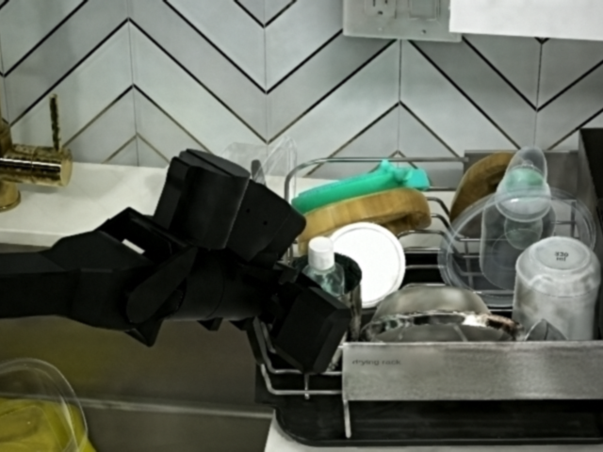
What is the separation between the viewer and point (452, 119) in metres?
2.030

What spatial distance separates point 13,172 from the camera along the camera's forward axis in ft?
6.604

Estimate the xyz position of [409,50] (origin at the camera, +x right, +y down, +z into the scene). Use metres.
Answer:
(0.116, -0.190, 1.990)

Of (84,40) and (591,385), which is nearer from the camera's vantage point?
(591,385)

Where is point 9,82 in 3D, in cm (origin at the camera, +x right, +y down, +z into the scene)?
(-32.9, -16.2, 208.3)

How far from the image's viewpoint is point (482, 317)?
1.617 m

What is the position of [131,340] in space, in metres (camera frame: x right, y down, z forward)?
(-0.191, 0.129, 2.078)

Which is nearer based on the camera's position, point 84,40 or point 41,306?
point 41,306

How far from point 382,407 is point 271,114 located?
0.440 meters

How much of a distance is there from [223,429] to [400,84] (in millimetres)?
440

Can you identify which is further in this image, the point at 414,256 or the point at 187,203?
the point at 414,256

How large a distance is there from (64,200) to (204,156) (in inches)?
26.72

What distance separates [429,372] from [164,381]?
53.1 centimetres

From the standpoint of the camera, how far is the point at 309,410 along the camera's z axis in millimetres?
1752

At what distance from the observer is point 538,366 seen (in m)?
1.645

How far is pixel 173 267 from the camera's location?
4.471ft

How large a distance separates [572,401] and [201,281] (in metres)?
0.498

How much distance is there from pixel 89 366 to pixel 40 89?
0.320 m

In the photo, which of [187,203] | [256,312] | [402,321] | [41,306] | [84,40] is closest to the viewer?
[41,306]

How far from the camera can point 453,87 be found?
2.007 meters

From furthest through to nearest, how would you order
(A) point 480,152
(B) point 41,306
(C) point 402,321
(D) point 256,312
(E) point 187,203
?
(A) point 480,152 → (C) point 402,321 → (D) point 256,312 → (E) point 187,203 → (B) point 41,306

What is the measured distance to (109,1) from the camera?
2.007m

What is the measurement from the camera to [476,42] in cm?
197.3
